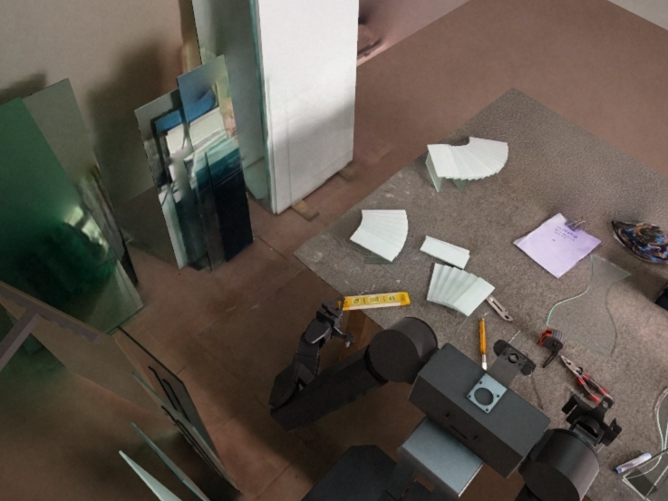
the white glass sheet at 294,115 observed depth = 2.97 metres
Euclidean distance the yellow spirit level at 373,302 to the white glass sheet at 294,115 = 1.22 metres
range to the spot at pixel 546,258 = 2.26 metres
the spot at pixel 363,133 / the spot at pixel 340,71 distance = 0.67 metres
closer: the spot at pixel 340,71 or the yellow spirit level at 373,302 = The yellow spirit level at 373,302
